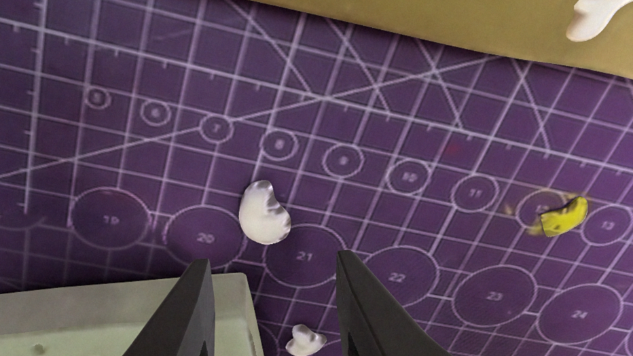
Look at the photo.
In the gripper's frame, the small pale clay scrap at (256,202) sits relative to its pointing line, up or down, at 3 mm up.
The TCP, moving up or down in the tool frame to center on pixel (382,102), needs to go 26 mm up.
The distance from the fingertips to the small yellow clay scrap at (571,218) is 79 mm.
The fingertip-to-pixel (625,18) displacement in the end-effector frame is 68 mm right, 48 mm up and 15 mm forward.
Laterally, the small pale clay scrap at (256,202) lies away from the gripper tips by 3 mm left.
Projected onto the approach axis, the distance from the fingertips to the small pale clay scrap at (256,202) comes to 21 mm.
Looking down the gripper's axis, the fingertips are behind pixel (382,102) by 25 mm.
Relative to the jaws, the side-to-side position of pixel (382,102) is 25 mm right.
